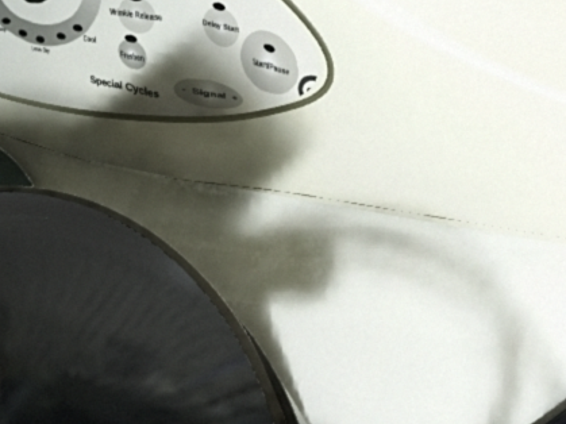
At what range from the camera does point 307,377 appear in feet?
0.908

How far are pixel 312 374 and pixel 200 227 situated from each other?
0.101 m

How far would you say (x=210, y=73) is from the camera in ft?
0.974

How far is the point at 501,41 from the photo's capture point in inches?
10.02

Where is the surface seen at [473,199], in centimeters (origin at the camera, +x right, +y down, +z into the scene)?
(9.7, -0.6, 29.1)

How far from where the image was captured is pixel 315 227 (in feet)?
1.034

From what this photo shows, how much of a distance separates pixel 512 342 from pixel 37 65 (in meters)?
0.304

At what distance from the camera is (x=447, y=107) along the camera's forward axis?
265 millimetres

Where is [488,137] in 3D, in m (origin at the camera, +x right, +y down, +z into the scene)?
(0.097, -0.035, 0.268)

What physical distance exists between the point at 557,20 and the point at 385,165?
0.116m

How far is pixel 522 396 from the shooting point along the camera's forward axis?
0.257 meters

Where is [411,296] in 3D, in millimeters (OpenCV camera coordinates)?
(63, 43, 290)

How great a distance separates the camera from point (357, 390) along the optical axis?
27.0 cm

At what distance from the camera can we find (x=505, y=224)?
295 millimetres

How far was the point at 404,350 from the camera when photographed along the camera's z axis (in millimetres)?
277
